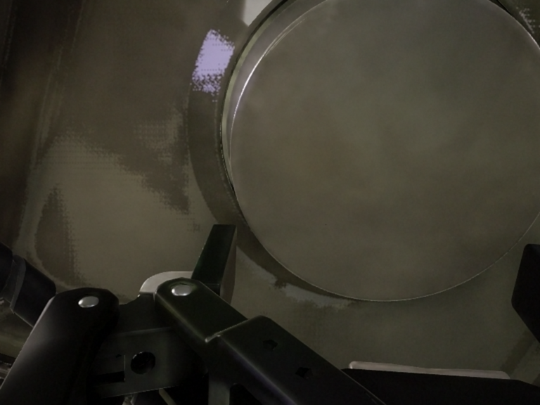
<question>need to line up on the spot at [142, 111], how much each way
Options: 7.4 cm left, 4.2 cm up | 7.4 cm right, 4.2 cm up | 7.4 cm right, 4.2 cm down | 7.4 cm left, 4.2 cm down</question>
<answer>7.4 cm left, 4.2 cm up</answer>
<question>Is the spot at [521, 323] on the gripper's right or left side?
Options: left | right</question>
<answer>right</answer>
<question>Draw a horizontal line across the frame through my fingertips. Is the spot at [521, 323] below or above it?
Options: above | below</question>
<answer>below</answer>
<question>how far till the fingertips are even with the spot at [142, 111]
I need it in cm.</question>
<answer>0.8 cm.</answer>
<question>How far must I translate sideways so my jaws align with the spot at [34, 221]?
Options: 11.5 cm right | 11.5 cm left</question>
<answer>11.5 cm left</answer>
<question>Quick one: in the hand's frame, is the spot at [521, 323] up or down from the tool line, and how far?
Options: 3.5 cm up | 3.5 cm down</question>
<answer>3.5 cm down</answer>
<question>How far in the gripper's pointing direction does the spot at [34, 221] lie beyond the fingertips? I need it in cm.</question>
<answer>0.8 cm.</answer>
